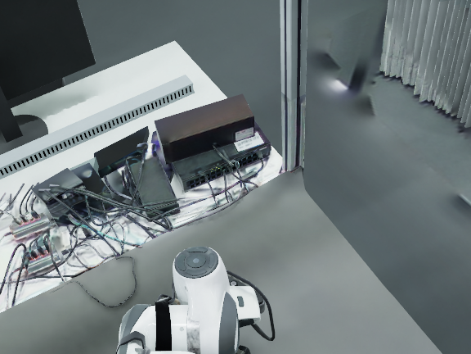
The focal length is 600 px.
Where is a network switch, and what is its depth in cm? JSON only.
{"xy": [251, 149], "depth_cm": 155.1}
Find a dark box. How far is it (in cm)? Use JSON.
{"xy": [186, 125], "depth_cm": 154.6}
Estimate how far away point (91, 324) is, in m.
1.314
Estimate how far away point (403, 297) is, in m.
2.070
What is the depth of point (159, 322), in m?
0.888
